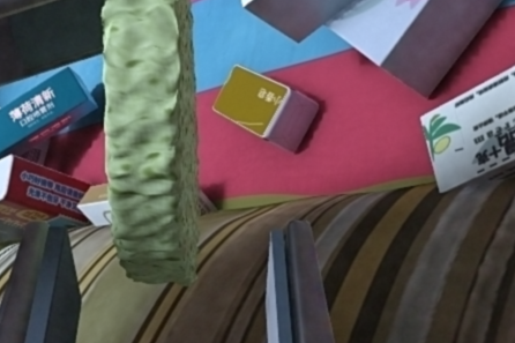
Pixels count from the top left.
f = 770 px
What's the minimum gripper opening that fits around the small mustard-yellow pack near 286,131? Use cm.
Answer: 2.6 centimetres
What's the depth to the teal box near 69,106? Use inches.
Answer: 18.6 inches
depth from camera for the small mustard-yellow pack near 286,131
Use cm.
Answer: 34.5 centimetres
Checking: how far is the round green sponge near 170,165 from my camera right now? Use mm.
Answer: 120 millimetres
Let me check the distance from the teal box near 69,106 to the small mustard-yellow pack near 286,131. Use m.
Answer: 0.177 metres
